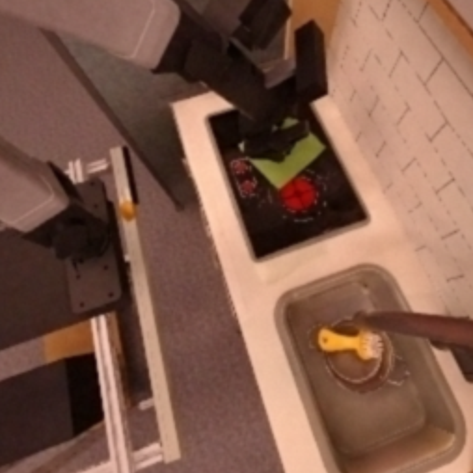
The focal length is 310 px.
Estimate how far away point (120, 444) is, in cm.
38.0
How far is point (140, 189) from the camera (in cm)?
121.3
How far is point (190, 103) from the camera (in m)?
0.563
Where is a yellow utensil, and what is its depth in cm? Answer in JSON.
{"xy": [365, 343], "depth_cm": 44.9}
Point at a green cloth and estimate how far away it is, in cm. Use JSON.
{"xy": [295, 159], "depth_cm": 50.5}
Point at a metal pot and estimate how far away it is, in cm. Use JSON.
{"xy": [362, 369], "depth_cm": 45.3}
